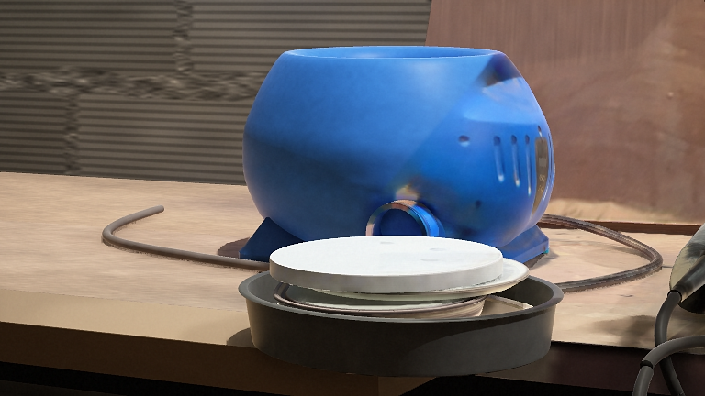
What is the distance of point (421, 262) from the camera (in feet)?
3.662

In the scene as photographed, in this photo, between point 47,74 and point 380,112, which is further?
point 47,74

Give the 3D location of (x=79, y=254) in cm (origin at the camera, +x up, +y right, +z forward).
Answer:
(-4.7, -22.6, 150.5)

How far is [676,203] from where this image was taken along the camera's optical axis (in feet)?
5.132

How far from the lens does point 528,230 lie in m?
1.456

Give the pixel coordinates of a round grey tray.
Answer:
(366,336)

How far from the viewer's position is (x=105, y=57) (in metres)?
1.995

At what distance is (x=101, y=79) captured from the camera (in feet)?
6.564

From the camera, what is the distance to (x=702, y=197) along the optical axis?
1.556 m

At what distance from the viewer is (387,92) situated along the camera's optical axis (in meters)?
1.346

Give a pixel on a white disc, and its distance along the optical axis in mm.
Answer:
[391, 274], 1077 mm

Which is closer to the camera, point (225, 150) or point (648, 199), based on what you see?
point (648, 199)

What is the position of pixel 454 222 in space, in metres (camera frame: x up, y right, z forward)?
(-0.018, 0.075, 1.333)

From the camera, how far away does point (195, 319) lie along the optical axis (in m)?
1.232

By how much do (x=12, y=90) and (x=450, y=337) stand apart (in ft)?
3.684

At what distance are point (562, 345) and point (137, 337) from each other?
0.274m

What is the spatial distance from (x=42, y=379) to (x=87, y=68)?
0.541 meters

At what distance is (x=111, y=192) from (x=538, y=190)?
2.067 ft
